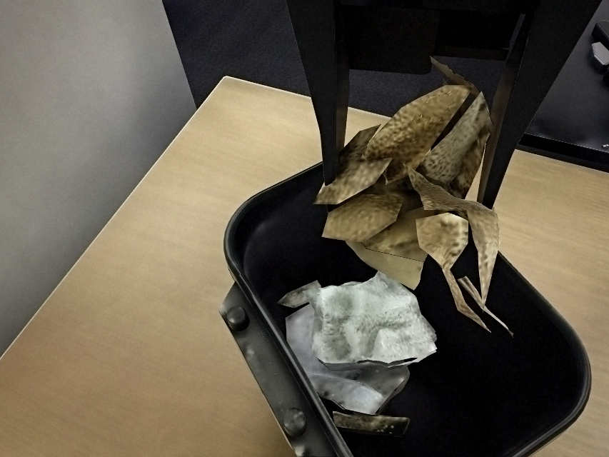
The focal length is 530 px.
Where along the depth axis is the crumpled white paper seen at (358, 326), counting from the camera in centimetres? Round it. 29 centimeters
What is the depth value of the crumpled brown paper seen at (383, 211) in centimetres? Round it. 22 centimeters
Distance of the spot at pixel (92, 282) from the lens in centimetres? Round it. 48 centimeters
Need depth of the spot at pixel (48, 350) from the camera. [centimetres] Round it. 45 centimeters
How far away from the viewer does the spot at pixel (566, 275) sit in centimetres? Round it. 45 centimeters
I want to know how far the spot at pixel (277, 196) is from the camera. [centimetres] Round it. 32 centimeters
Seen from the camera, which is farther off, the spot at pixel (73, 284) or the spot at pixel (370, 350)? the spot at pixel (73, 284)
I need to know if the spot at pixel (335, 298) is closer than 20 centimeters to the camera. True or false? false
